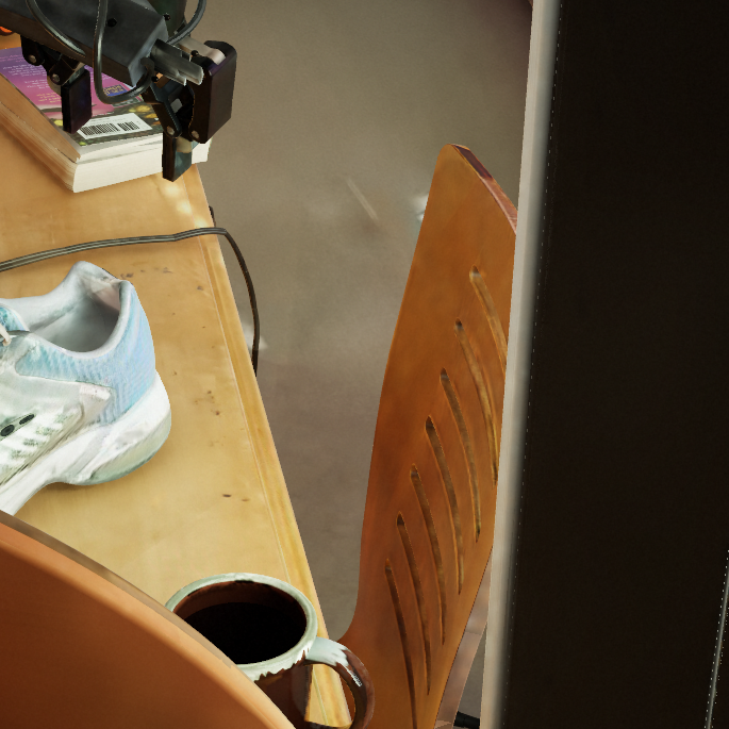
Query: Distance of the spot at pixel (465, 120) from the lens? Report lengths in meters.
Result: Roughly 3.49 m
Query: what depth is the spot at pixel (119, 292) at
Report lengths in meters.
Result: Roughly 1.47 m
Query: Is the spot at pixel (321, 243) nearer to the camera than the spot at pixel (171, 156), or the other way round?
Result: The spot at pixel (171, 156)
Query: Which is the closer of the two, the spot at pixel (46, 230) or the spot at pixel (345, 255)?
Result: The spot at pixel (46, 230)
